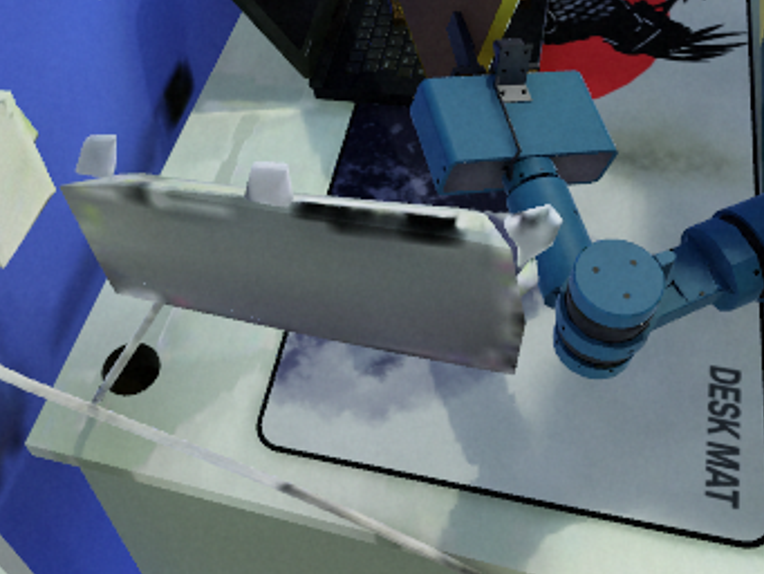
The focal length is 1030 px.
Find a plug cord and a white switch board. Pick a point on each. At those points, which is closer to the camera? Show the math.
Plug cord: pixel (364, 521), depth ≈ 76.8 cm
White switch board: pixel (424, 310), depth ≈ 51.4 cm
Depths: 51.4 < 76.8
Answer: white switch board
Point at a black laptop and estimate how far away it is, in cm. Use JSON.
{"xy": [328, 23], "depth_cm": 116.7}
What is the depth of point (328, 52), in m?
1.144
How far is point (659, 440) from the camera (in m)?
0.806
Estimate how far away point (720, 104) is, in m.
1.041
